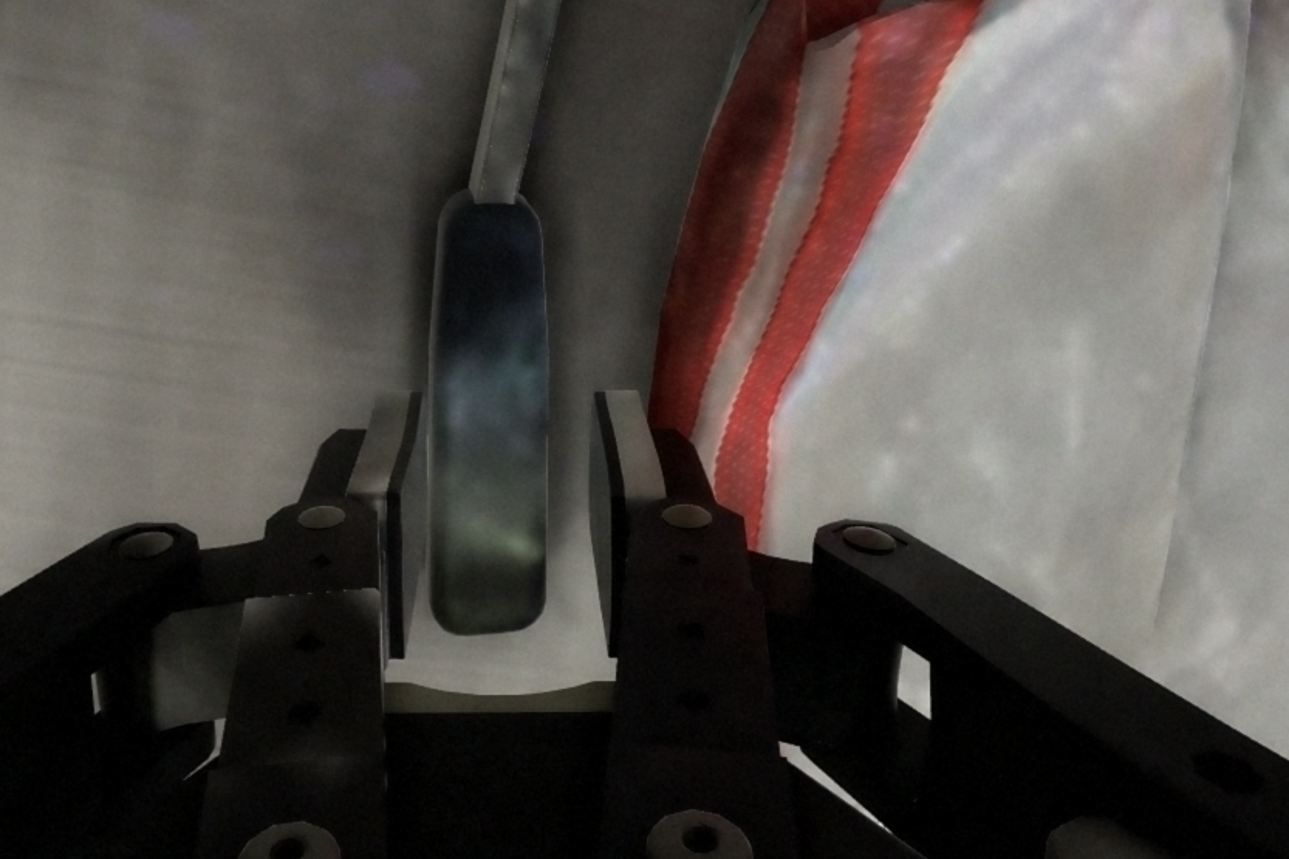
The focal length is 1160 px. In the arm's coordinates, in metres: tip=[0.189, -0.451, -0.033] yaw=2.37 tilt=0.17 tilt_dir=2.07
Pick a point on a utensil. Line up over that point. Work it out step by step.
Utensil: pixel (502, 378)
Spot straight below the gripper: (497, 429)
Gap right in the picture ≈ 0.001 m
Gap up in the picture ≈ 0.009 m
Picture right, in the arm's axes = (cos(yaw), sin(yaw)) = (cos(2.37), sin(2.37)) = (-0.717, 0.697)
Picture up, in the arm's axes = (-sin(yaw), cos(yaw)) = (-0.697, -0.717)
Move = gap right * picture right + gap up * picture up = 0.001 * (-0.717, 0.697) + 0.009 * (-0.697, -0.717) = (-0.007, -0.006) m
Goal = tip + move = (0.189, -0.451) + (-0.007, -0.006) = (0.182, -0.457) m
Distance to move = sqrt((-0.007)^2 + (-0.006)^2) = 0.009 m
Already lined up (within 0.02 m)? 0.009 < 0.02, so yes
